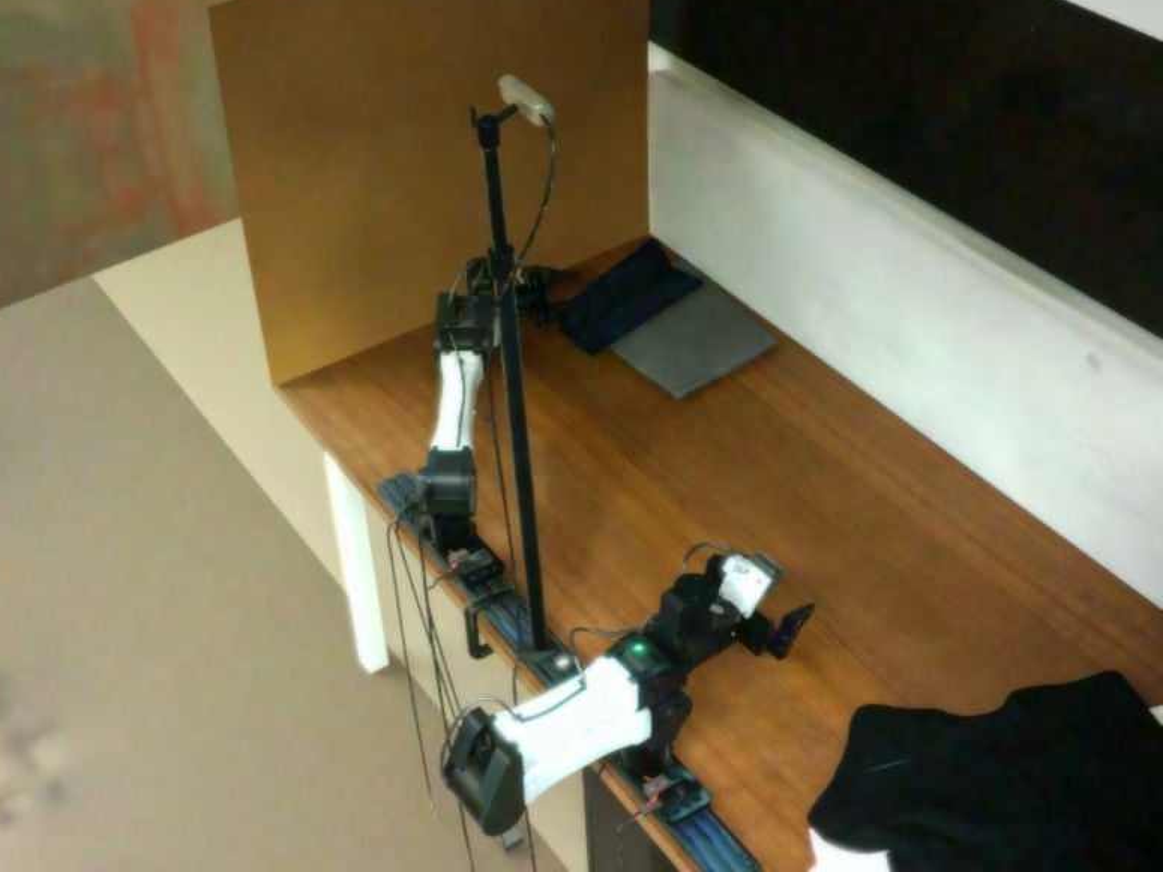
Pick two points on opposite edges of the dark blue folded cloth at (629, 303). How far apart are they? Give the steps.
Physical size: about 12.1 cm
Opposite edges: (605, 271), (644, 322)
Size in pixels = sqrt((644 - 605)^2 + (322 - 271)^2) = 64 px
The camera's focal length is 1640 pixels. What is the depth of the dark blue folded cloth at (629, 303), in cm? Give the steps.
Distance from the camera = focal length * physical size / size in pixels = 1640 * 12.1 / 64 = 310.1 cm
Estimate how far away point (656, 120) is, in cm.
304.7
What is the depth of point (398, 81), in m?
2.745
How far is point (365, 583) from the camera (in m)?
3.207
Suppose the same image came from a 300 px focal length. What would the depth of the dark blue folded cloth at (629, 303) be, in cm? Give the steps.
Distance from the camera = focal length * physical size / size in pixels = 300 * 12.1 / 64 = 56.7 cm
